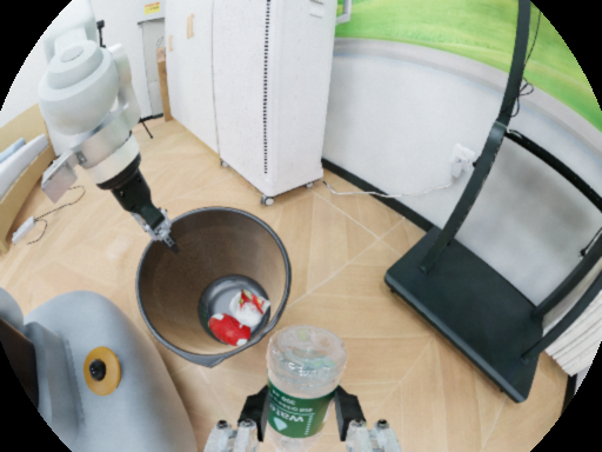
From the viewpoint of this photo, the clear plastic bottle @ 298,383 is 111 millimeters away.
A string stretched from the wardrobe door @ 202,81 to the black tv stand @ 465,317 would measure 1679 millimeters.
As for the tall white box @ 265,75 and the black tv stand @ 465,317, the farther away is the tall white box.
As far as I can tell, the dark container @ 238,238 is 405 millimeters from the camera.
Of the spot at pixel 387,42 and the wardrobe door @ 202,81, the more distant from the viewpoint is the wardrobe door @ 202,81.
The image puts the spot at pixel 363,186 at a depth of 1134 millimeters.
